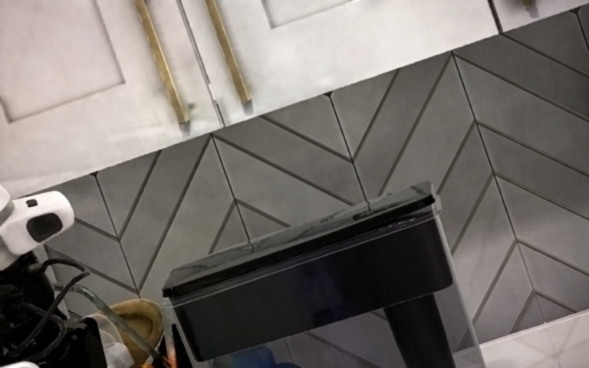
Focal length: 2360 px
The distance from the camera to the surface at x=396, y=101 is 9.0 ft.
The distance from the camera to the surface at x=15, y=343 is 7.2 ft.
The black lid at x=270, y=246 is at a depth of 7.6 ft.
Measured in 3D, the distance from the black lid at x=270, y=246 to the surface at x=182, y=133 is 0.7 ft.
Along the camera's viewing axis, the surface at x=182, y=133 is 8.1 ft out.
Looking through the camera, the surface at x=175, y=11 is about 8.0 ft away.
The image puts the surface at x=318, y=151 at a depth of 9.1 ft.
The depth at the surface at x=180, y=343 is 8.4 ft.
